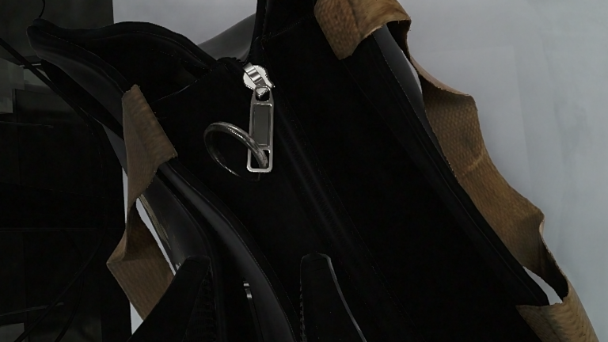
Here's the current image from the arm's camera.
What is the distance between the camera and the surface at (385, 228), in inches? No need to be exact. It's about 8 in away.
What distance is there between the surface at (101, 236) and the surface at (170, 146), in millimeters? Around 278 mm.
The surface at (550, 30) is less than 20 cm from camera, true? No.
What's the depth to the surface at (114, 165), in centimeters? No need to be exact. I'd estimate 98 cm.
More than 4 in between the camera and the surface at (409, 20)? Yes.
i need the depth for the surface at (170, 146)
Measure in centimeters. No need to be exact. It's 19 cm away.
